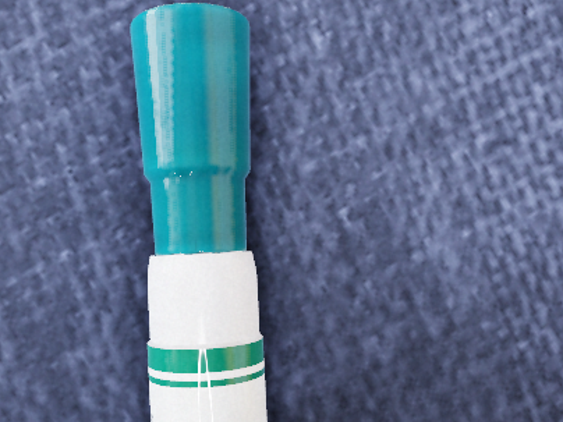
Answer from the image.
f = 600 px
Between the surface at x=484, y=333 and the marker near x=201, y=330, what's the distance?
=> 51 millimeters
Please determine how far apart the surface at x=38, y=245 and the surface at x=205, y=237 are.
=> 32 millimeters
Can you tell how far the marker near x=201, y=330 is from the camera?
=> 81 millimeters
Next, the distance between the surface at x=266, y=341 and the surface at x=321, y=208.
=> 24 millimeters
Camera distance of the surface at x=470, y=107?
=> 106 millimeters
Which one is less deep in the scene, the surface at x=205, y=237 or the surface at x=390, y=16?
=> the surface at x=205, y=237
I'd like the distance from the camera to the surface at x=38, y=245.
=> 96 millimeters
What's the camera's distance to the surface at x=321, y=208?
=> 102 millimeters
